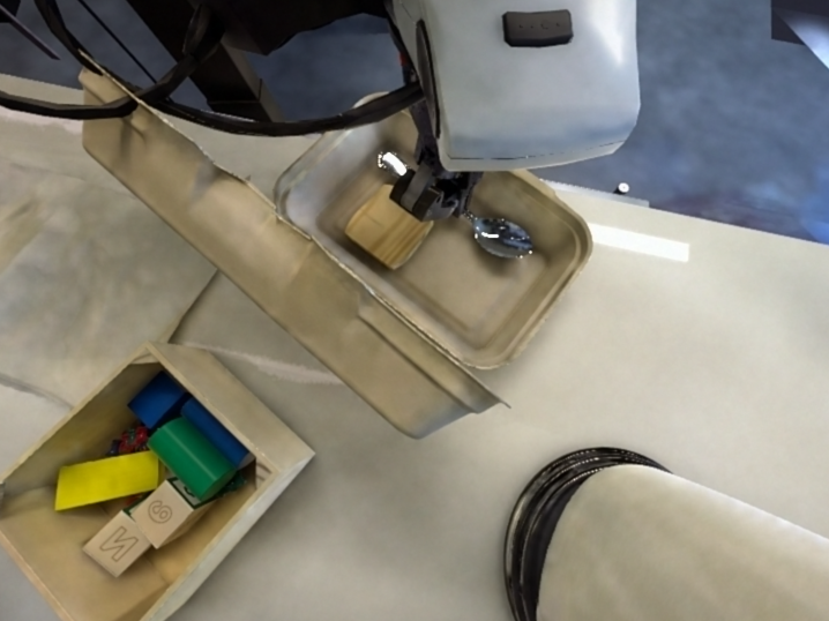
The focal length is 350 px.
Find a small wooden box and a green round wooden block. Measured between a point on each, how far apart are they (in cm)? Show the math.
Small wooden box: at (185, 561), depth ≈ 25.7 cm
Green round wooden block: at (204, 472), depth ≈ 24.3 cm
Difference in the image plane ≈ 7.5 cm
Depth difference = 25.7 − 24.3 = 1.4 cm
Total distance = √(difference in the image plane² + depth difference²) = √(7.5² + 1.4²) = 7.6 cm
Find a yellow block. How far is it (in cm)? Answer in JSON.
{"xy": [84, 485], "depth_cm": 24.5}
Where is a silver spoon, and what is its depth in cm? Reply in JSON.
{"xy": [516, 240], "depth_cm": 31.1}
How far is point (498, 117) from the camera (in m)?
0.10
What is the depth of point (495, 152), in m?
0.11
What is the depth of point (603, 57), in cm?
10.5
